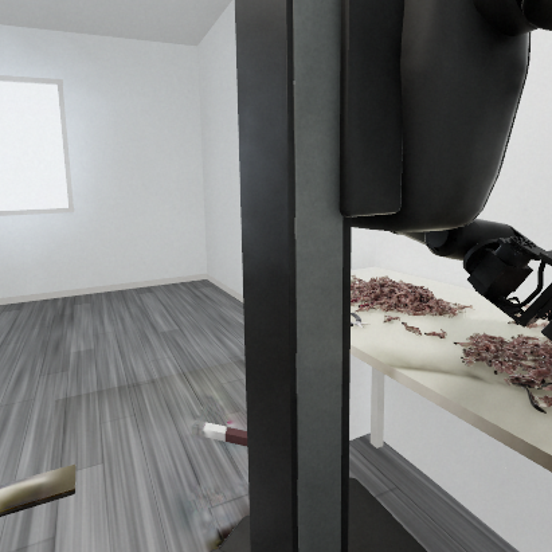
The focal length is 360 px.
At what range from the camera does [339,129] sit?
1.429 ft

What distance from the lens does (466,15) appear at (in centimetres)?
40.9

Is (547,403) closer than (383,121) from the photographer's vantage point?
No

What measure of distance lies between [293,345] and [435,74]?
360 mm

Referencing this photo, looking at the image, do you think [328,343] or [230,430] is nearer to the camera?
[328,343]

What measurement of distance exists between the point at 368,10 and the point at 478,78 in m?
0.146

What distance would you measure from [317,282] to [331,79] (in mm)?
241

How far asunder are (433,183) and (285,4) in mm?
275

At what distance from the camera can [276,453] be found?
545 mm

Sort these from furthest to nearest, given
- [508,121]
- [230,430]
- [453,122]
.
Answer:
[230,430] → [508,121] → [453,122]

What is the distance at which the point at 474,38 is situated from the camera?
0.414m

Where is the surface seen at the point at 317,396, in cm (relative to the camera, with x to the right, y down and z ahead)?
(4.5, 15.0, 50.1)

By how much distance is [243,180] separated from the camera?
52.3 cm

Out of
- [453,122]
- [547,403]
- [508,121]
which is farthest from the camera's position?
[547,403]

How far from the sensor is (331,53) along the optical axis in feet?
1.342

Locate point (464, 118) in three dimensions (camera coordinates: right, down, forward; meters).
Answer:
(0.212, -0.188, 0.445)

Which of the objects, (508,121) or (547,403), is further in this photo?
(547,403)

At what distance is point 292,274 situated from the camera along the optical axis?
1.468 ft

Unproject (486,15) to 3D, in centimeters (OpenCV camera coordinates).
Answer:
(22.3, -28.7, 40.7)

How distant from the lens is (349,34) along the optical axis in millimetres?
402

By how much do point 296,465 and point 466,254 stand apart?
41.4 cm

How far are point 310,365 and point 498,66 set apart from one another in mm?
411

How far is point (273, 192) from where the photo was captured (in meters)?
0.453
